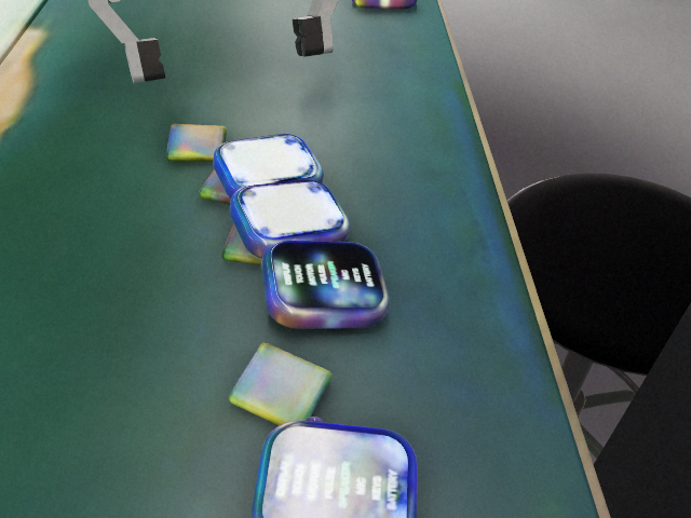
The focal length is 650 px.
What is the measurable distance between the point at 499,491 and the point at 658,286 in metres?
0.51

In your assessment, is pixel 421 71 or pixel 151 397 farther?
pixel 421 71

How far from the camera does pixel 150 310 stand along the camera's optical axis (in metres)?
0.27

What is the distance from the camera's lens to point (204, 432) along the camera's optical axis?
0.23 metres

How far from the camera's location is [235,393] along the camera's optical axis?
0.775 ft

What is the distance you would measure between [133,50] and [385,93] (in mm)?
169

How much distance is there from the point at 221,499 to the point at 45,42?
36.0cm

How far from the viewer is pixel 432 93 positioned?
0.41 metres

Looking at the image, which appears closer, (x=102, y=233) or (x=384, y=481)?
(x=384, y=481)

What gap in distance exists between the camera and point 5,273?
282mm

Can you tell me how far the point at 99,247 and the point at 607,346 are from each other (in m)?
0.49

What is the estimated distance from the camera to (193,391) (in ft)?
0.79

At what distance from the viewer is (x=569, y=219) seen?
28.70 inches

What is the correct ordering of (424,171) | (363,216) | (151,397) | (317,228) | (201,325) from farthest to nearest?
(424,171)
(363,216)
(317,228)
(201,325)
(151,397)

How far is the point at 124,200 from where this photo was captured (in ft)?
1.05

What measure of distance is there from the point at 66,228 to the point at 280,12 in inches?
10.40

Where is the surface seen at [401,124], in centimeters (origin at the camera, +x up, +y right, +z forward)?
(7.9, 3.2, 38.1)

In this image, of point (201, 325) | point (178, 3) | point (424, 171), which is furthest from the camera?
point (178, 3)

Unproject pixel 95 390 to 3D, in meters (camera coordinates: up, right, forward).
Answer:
(-0.049, -0.093, 0.241)

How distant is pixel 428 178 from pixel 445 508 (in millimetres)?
180

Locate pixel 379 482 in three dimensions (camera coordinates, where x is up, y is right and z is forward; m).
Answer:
(-0.070, 0.011, 0.203)

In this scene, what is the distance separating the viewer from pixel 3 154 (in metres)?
0.34

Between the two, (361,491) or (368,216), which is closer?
(361,491)
